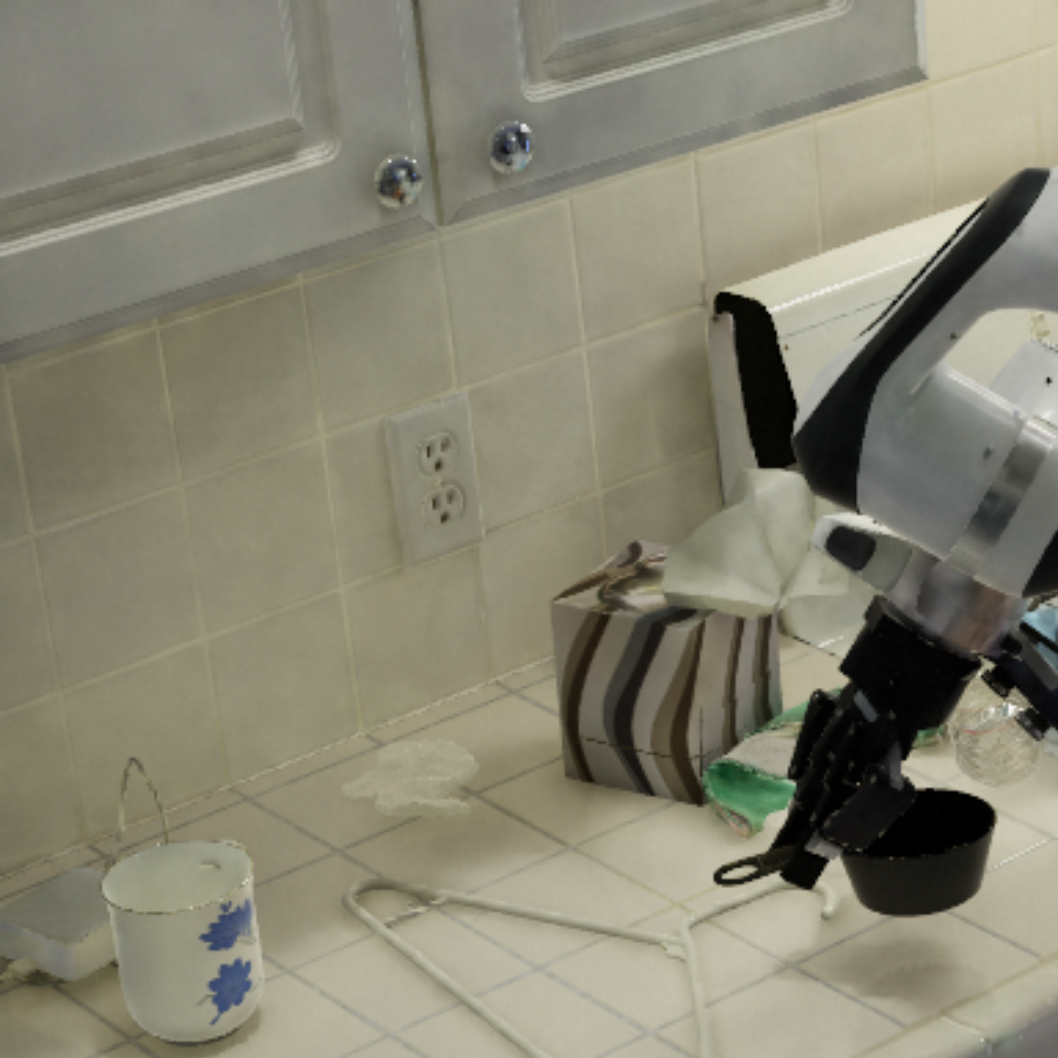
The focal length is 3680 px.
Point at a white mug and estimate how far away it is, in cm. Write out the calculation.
Position in the image: (194, 921)
Edges: (173, 843), (193, 1046)
Size in the image = sqrt((193 - 173)**2 + (1046 - 843)**2) = 204 px
Actual size ~ 12.4 cm
Distance from the camera = focal length * actual size / size in the image = 3680 * 12.4 / 204 = 223.7 cm
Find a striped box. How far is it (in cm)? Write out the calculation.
Position in the image: (613, 626)
Edges: (657, 543), (677, 801)
Size in the image = sqrt((677 - 657)**2 + (801 - 543)**2) = 259 px
Actual size ~ 18.3 cm
Distance from the camera = focal length * actual size / size in the image = 3680 * 18.3 / 259 = 260.0 cm
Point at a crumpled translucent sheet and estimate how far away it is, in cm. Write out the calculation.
Position in the image: (417, 764)
Edges: (358, 779), (471, 779)
Size in the image = 471 - 358 = 113 px
Actual size ~ 7.8 cm
Distance from the camera = focal length * actual size / size in the image = 3680 * 7.8 / 113 = 254.0 cm
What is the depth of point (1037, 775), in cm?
245.0
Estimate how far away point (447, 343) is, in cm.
252.4
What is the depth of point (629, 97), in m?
2.18
